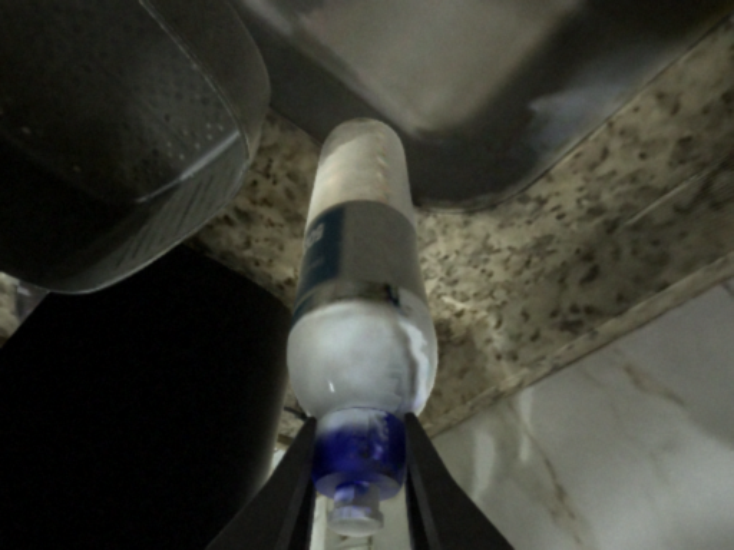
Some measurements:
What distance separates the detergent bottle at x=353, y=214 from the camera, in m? Around 0.168 metres
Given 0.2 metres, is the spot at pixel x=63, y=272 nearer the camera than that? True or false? False
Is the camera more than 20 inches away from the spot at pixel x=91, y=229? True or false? False
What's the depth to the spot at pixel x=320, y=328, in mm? Around 128 millimetres
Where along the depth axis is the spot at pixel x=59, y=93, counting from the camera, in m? Around 0.267 metres
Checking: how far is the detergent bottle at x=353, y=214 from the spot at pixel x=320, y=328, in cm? Around 6.0 centimetres
